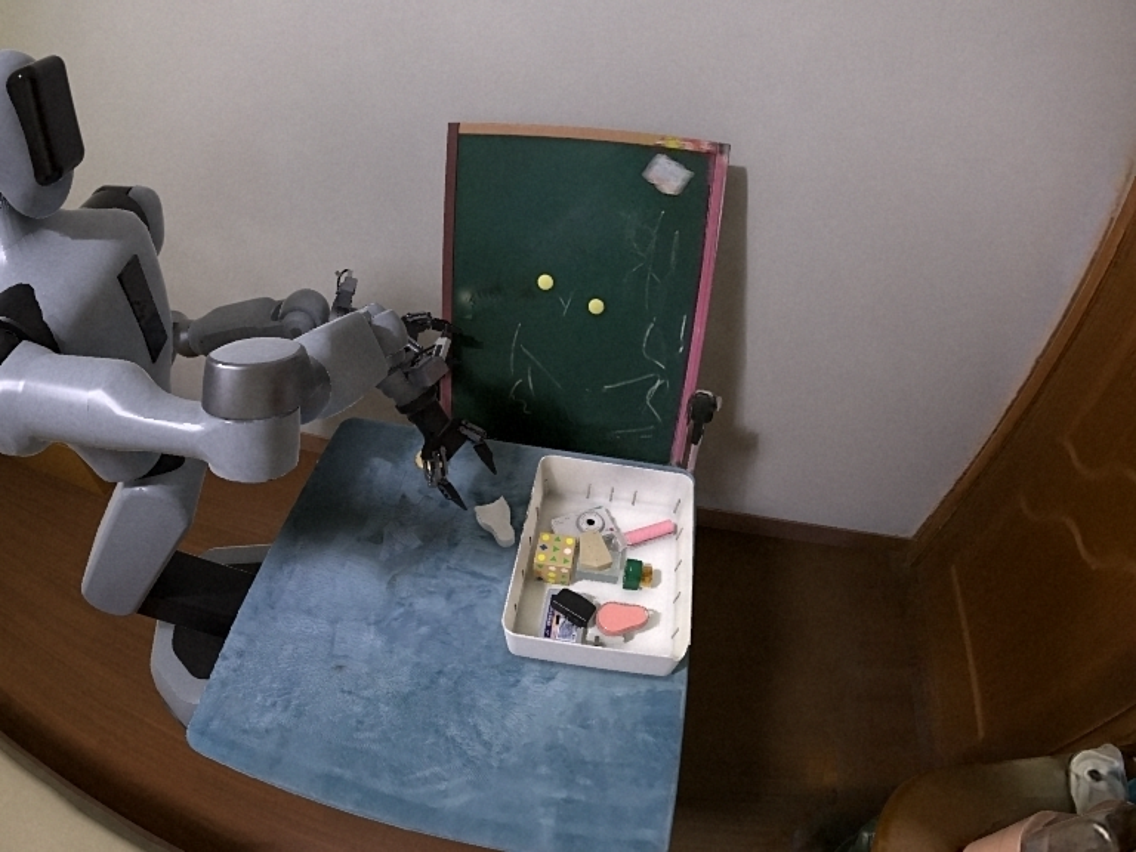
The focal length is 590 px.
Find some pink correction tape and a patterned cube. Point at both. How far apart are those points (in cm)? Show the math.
Pink correction tape: pixel (611, 620), depth: about 79.0 cm
Patterned cube: pixel (552, 558), depth: about 84.6 cm
Difference in the image plane: about 11.4 cm
Depth difference = 84.6 - 79.0 = 5.6 cm
Straight-line distance = sqrt(difference in the image plane^2 + depth difference^2) = sqrt(11.4^2 + 5.6^2) = 12.7 cm
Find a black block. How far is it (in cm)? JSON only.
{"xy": [579, 611], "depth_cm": 78.5}
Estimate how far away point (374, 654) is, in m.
0.771
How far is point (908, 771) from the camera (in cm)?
123.0
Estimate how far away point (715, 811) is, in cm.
119.2
